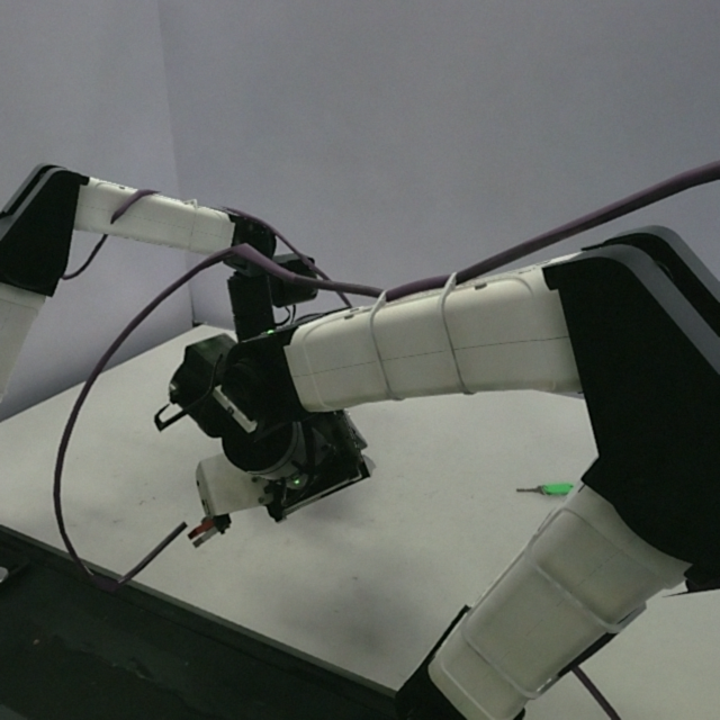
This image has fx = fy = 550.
Q1. What's the 3D distance the spot at (462, 126) to the spot at (359, 261)?
A1. 334 millimeters

Q2. Please tell me the depth of the spot at (183, 615) as seen from the camera.
A2. 594 millimeters

Q3. Distance of the spot at (462, 126) from camera < 2300 millimeters?
A3. Yes

Q4. Judging by depth only, is the spot at (359, 261) nearer to the viewer than the spot at (531, 468)?
A4. No

Q5. Compute the depth of the spot at (158, 385) in camera coordinates.
A5. 1069 millimeters

Q6. what's the real distance the spot at (158, 385) to the spot at (531, 468)
A6. 705 millimeters

Q7. Does the spot at (610, 662) sit beyond the 200 millimeters mark from the camera?
A7. Yes

Q8. How far does the spot at (101, 282) sit from the spot at (183, 615)?
A8. 776 millimeters

